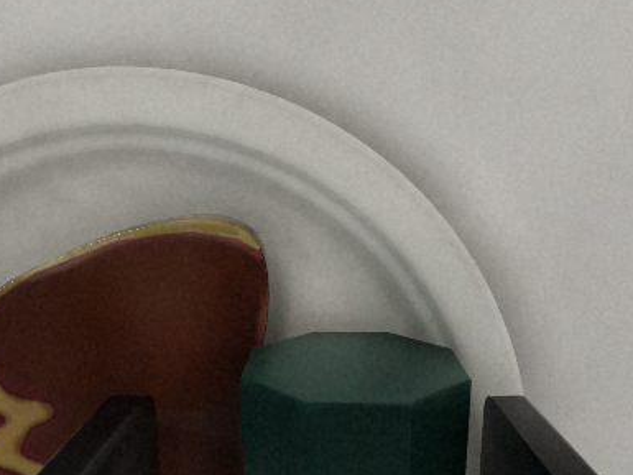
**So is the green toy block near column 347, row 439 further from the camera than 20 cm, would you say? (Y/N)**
N

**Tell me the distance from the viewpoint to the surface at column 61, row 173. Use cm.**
approximately 12.2 cm

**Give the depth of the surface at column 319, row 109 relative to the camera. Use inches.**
approximately 5.1 in

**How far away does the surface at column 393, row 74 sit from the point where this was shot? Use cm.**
approximately 12.9 cm

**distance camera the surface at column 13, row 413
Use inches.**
approximately 4.6 in

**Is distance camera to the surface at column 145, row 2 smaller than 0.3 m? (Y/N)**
Y

